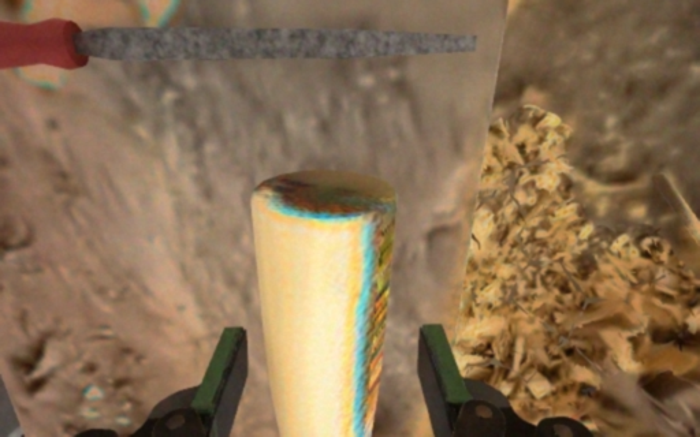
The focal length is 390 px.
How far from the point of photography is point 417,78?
0.473ft

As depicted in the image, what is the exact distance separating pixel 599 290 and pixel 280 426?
311mm

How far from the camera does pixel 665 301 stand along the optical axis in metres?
0.33

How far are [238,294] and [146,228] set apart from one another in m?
0.05

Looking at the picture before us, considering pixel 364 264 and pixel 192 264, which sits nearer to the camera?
pixel 364 264

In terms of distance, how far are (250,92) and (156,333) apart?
11.8 centimetres

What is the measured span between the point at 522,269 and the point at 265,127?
0.29 meters

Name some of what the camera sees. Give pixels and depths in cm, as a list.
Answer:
- yellow handle [305, 337]: 12.8 cm
- steel file [136, 44]: 12.9 cm

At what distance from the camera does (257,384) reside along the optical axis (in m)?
0.19

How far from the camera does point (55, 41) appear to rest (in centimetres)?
12.2

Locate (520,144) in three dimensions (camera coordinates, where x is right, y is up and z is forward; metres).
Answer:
(0.134, 0.059, 0.308)

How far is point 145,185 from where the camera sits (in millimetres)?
155

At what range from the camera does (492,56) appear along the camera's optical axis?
14.4cm

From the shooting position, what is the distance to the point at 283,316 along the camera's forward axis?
12.8 centimetres

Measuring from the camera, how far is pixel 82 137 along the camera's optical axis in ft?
0.48

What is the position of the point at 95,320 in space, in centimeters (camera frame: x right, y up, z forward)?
(-11.5, -4.6, 17.6)

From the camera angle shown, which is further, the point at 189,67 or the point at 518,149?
the point at 518,149

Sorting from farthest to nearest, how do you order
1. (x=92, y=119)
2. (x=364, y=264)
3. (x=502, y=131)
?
(x=502, y=131)
(x=92, y=119)
(x=364, y=264)
